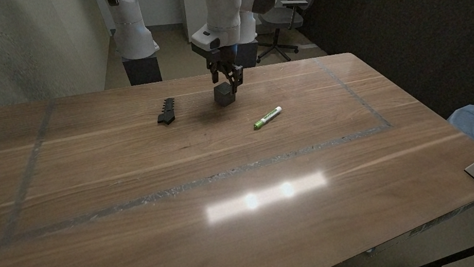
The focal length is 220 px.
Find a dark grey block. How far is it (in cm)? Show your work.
Pixel: (219, 91)
Endpoints: (217, 84), (229, 104)
Size in pixels = sqrt((229 - 217)**2 + (104 - 84)**2) = 23 px
Real size ~ 7.7 cm
Distance = focal length * real size / size in pixels = 220 * 7.7 / 23 = 73.7 cm
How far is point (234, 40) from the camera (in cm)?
56.5
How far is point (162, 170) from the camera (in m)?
0.56
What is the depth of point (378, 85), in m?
0.87
